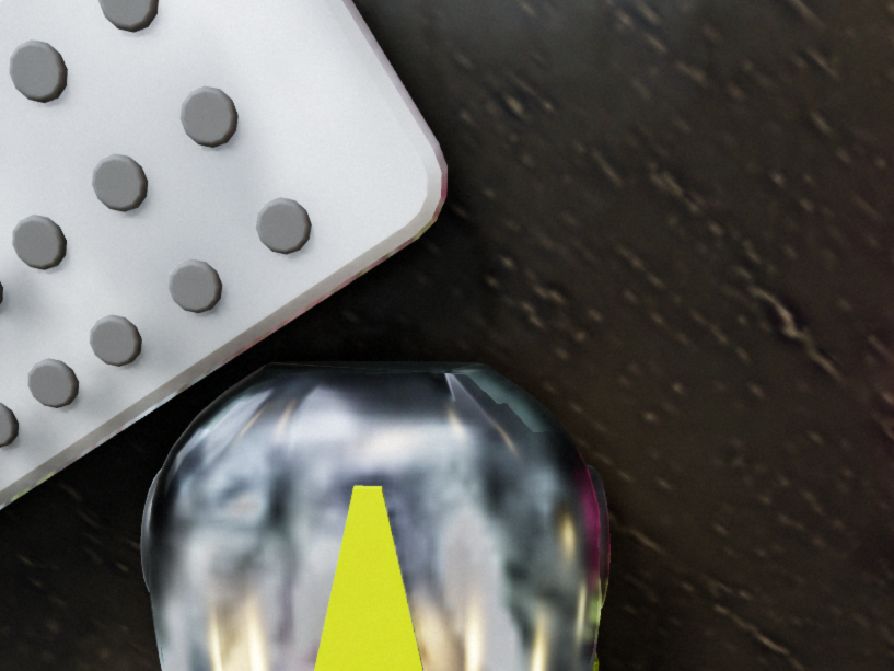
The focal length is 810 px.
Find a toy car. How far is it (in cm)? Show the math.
Position in the image: (316, 629)
Edge pixels: (149, 591), (606, 591)
Apparent span = 606 - 149 = 457 px
Actual span ≈ 5.1 cm
Depth = focal length × actual span / apparent span = 810 × 5.1 / 457 = 9.0 cm
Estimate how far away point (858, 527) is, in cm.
10.5
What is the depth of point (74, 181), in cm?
8.5
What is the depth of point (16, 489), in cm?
9.9
